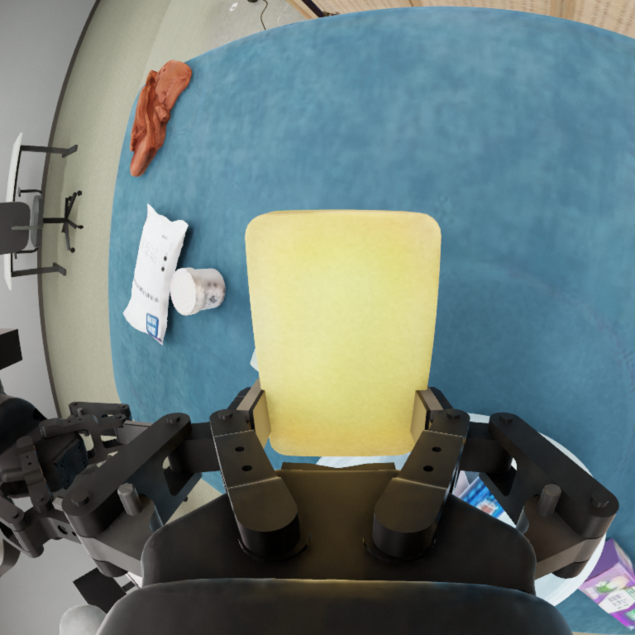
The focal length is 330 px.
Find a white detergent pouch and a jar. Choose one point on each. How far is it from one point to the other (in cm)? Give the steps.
White detergent pouch: at (151, 300), depth ≈ 40.4 cm
Jar: at (212, 296), depth ≈ 35.4 cm
Gap in the image plane ≈ 12.0 cm
Depth gap = 40.4 - 35.4 = 5.0 cm
Straight-line distance = sqrt(gap in the image plane^2 + depth gap^2) = sqrt(12.0^2 + 5.0^2) = 13.0 cm
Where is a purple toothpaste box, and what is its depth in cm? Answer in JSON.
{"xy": [613, 562], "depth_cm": 17.9}
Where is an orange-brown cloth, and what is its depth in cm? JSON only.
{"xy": [164, 90], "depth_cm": 36.9}
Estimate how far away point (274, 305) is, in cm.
11.8
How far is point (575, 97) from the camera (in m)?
0.180
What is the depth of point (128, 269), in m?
0.486
